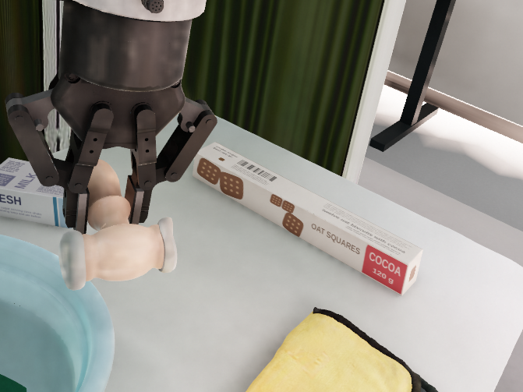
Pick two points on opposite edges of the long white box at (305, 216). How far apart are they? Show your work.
Real size ≈ 5.5 cm
Opposite edges: (295, 235), (318, 195)
Size in the image = √((318 − 295)² + (235 − 195)²) = 46 px
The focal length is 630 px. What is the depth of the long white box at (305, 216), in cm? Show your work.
Distance from the camera = focal length × real size ÷ size in the image = 630 × 5.5 ÷ 46 = 75.3 cm
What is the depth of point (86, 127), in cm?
40.0
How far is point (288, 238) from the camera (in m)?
0.750
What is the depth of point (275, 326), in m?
0.617
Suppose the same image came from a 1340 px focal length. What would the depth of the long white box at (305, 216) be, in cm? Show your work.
Distance from the camera = focal length × real size ÷ size in the image = 1340 × 5.5 ÷ 46 = 160.2 cm
